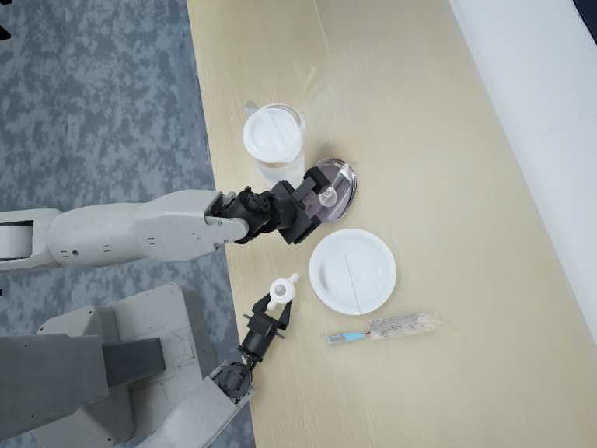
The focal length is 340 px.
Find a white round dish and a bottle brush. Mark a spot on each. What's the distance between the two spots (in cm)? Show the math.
White round dish: pixel (336, 295), depth ≈ 82.0 cm
Bottle brush: pixel (425, 323), depth ≈ 76.7 cm
Gap across the image ≈ 20.3 cm
Depth gap = 82.0 - 76.7 = 5.3 cm
Distance = √(gap across the image² + depth gap²) = √(20.3² + 5.3²) = 21.0 cm
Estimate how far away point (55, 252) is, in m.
0.542
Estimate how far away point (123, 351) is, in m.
1.051
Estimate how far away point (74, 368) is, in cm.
80.7
